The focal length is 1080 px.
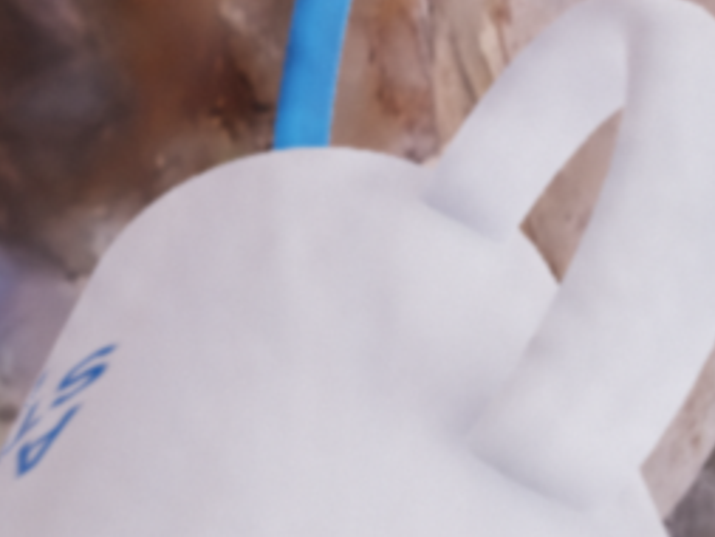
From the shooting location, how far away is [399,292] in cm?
11.6

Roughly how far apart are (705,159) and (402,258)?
44 millimetres

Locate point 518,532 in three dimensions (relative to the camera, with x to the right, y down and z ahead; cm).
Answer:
(1.2, 2.0, 8.1)

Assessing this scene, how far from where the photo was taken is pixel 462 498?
0.270 feet

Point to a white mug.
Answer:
[241,431]

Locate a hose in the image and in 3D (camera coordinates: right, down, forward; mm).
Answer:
(326, 32), at (-10, -78, 362)

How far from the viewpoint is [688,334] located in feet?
0.280

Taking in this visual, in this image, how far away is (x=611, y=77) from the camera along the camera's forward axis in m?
0.123

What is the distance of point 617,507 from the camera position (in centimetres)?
9.6

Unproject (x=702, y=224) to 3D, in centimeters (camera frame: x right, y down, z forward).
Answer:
(2.7, -0.3, 8.6)

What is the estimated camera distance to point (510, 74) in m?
0.134

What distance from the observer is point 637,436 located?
3.41 inches

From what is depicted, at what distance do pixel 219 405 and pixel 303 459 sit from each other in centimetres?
1.2

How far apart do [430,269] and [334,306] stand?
0.72 inches

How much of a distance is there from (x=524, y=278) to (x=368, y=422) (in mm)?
56

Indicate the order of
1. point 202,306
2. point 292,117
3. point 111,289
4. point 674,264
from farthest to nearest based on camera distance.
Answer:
point 292,117
point 111,289
point 202,306
point 674,264

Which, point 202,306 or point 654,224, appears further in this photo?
point 202,306

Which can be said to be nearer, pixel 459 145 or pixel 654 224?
pixel 654 224

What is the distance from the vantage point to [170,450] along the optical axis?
0.087m
